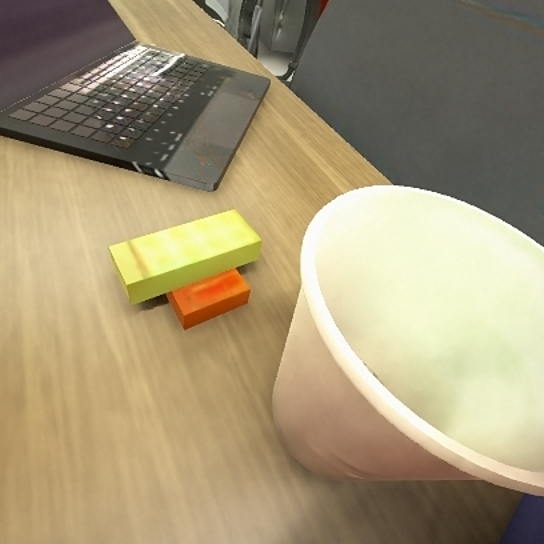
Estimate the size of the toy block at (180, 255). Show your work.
True size ~ 8.2 cm
Endpoints: (118, 276), (254, 231)
Apparent size = sqrt((254 - 118)**2 + (276 - 231)**2) = 143 px
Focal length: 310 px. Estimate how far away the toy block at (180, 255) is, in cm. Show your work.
Distance = focal length * true size / apparent size = 310 * 8.2 / 143 = 17.8 cm
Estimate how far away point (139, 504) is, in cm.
12.8
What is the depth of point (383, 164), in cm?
39.2
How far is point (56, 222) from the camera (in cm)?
21.4
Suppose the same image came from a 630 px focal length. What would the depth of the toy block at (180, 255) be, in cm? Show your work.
Distance = focal length * true size / apparent size = 630 * 8.2 / 143 = 36.1 cm
